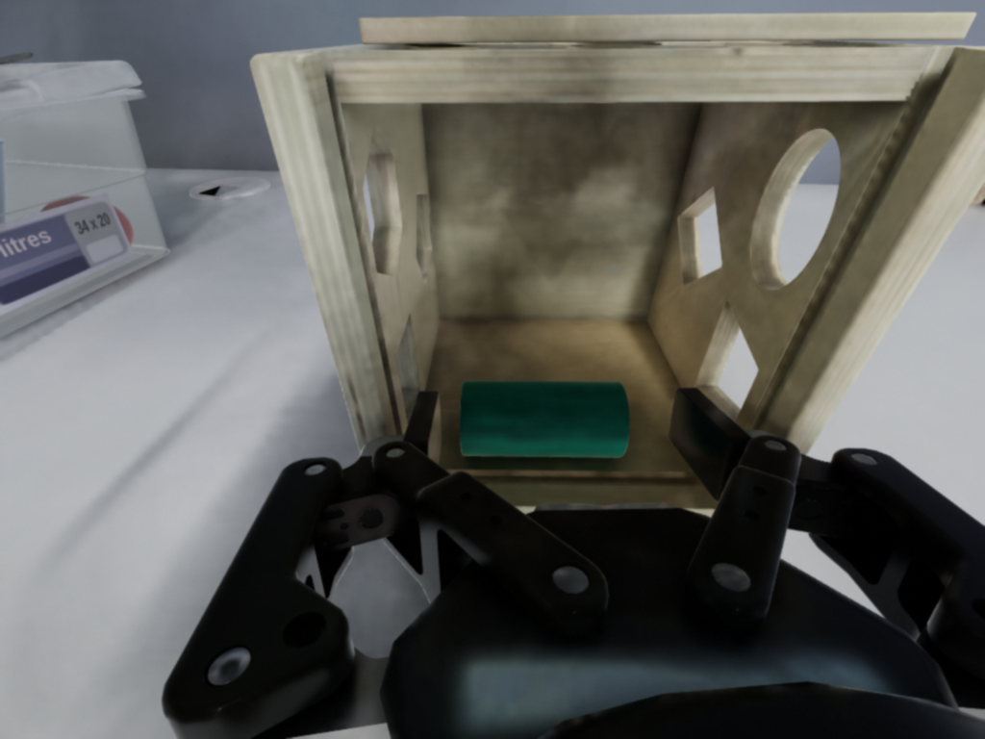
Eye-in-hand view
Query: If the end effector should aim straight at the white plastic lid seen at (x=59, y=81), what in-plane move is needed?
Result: left 27.6 cm and up 13.4 cm
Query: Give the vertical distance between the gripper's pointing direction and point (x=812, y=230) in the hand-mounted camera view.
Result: up 4.0 cm
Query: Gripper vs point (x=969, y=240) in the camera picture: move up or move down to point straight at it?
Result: up
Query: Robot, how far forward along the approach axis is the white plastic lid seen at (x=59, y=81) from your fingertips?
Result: 16.1 cm
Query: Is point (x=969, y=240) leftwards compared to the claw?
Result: nope
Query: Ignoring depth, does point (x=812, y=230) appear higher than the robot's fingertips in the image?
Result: yep
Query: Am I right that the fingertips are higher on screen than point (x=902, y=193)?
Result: nope
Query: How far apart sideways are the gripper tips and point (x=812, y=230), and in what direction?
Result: right 26.9 cm
